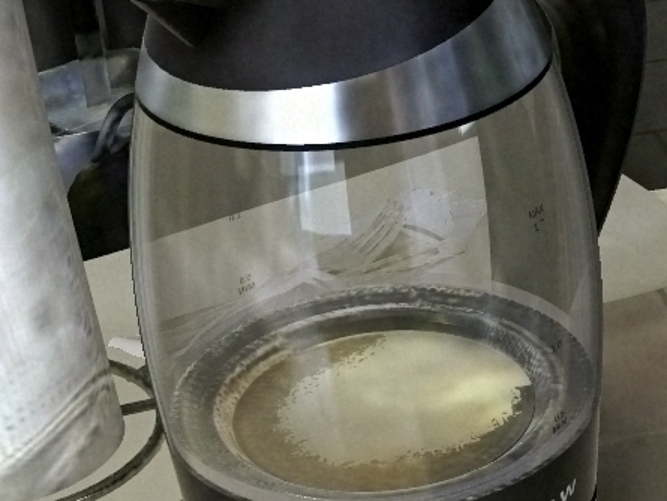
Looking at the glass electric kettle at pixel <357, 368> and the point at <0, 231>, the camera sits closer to the glass electric kettle at pixel <357, 368>.
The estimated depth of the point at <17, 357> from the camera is 72 cm.
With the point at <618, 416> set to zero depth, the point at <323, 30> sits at -20 cm.
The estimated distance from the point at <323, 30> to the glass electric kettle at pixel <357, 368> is 10 cm.
